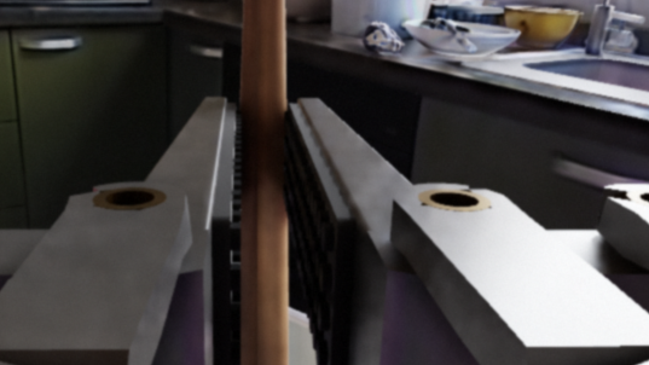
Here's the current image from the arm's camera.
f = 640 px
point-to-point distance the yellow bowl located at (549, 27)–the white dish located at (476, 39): 278mm
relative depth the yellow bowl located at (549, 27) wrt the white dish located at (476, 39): 198mm
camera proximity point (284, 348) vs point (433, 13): point (284, 348)
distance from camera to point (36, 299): 34mm
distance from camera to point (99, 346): 30mm
